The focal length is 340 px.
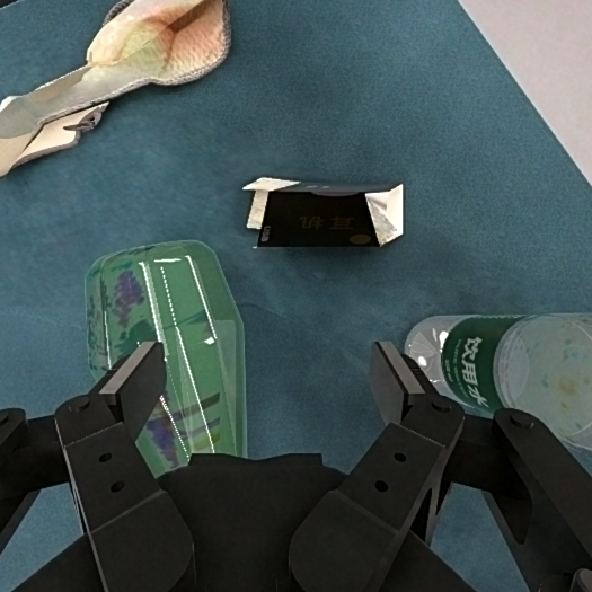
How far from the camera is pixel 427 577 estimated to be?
59 mm

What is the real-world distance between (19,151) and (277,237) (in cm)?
23.2

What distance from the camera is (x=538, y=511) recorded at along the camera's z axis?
76 mm

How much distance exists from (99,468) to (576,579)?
0.085 m

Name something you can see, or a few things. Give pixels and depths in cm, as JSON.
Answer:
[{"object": "cream cloth", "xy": [25, 126], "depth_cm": 25.6}]

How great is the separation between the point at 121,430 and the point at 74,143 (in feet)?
1.001

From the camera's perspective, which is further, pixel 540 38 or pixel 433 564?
pixel 540 38

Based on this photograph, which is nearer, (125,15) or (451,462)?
(451,462)

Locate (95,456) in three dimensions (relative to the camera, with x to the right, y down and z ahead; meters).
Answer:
(-0.043, 0.033, 0.072)

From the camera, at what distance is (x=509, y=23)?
1.167m

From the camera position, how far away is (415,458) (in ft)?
0.243

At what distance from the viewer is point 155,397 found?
0.426ft

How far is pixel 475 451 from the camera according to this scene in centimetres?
9.4

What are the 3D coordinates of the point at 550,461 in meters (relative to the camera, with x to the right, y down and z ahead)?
(0.057, 0.036, 0.081)

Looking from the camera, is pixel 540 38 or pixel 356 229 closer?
pixel 356 229

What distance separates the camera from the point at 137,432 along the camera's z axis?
114 mm

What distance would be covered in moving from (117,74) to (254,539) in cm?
33.4

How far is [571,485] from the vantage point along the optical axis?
76 mm
